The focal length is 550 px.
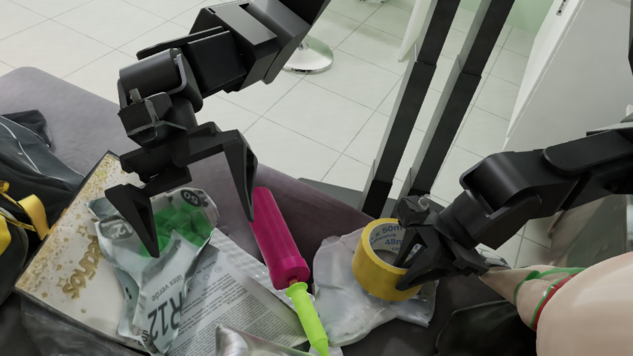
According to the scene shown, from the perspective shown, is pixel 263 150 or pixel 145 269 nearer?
pixel 145 269

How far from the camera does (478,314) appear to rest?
0.739 metres

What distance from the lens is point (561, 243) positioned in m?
1.978

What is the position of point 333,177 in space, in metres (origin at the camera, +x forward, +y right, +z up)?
(2.214, 0.069, 0.001)

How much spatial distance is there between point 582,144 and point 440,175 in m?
1.717

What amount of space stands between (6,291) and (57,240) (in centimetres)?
8.5

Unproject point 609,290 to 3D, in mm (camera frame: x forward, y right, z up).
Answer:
(428, 229, -88)

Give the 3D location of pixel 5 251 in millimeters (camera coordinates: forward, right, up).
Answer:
(596, -338, -80)

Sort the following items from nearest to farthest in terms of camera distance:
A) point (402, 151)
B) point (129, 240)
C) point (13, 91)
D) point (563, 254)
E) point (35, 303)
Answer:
point (35, 303) → point (129, 240) → point (13, 91) → point (402, 151) → point (563, 254)

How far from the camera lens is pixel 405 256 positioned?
0.672 metres

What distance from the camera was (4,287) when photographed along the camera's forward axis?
2.023 ft

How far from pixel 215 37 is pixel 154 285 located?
319 mm

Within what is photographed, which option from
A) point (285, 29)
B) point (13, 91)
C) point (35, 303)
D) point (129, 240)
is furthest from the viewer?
point (13, 91)

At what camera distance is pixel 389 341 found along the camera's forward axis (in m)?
0.705

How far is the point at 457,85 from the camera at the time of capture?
1.130 meters

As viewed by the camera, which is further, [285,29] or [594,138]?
[285,29]

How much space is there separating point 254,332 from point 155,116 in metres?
0.310

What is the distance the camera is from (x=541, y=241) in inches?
85.29

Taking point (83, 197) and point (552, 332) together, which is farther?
point (83, 197)

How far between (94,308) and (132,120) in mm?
258

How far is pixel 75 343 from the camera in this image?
1.932ft

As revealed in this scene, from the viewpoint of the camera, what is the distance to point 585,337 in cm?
42.3

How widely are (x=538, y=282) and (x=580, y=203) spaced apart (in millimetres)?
148
